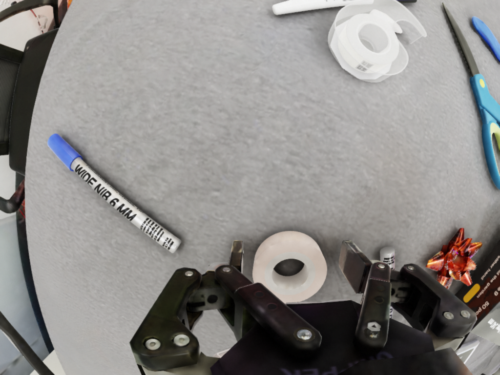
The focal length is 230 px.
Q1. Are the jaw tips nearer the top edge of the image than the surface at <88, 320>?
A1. yes

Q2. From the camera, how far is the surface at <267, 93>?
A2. 152 millimetres

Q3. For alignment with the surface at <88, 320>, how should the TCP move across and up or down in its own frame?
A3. left by 244 millimetres and down by 136 millimetres

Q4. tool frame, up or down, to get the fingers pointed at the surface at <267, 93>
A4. up

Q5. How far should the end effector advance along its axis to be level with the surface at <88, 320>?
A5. 19 millimetres

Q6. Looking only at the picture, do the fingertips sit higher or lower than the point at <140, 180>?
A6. lower

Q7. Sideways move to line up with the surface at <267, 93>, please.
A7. left by 19 millimetres

